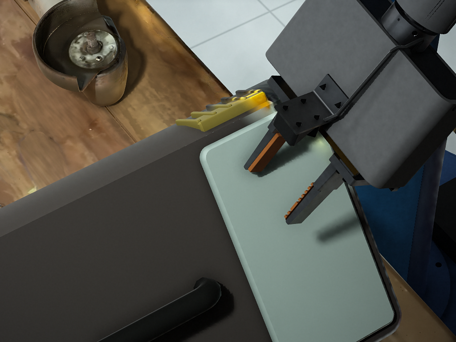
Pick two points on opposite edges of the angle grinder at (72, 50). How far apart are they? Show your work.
True size ≈ 10.2 cm
Endpoints: (35, 59), (123, 40)
Size in the image = √((123 - 35)² + (59 - 40)²) = 90 px
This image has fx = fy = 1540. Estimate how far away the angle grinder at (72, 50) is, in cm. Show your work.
Distance from the camera = focal length × true size / size in the image = 1540 × 10.2 / 90 = 174.5 cm
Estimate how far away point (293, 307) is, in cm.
117.5
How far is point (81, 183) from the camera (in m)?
1.118
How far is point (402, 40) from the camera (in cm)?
104.0
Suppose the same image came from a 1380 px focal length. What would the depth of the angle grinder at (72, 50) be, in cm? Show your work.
Distance from the camera = focal length × true size / size in the image = 1380 × 10.2 / 90 = 156.4 cm
